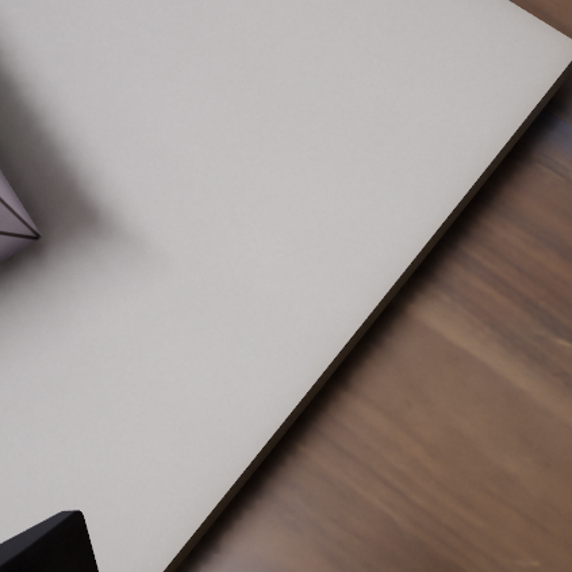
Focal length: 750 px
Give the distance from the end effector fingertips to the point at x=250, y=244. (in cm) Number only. 15.1
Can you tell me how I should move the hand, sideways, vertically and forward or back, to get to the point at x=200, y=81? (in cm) left 5.8, up 4.3, forward 18.7
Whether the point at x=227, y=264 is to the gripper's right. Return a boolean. False
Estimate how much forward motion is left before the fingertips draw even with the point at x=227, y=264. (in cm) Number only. 14.1
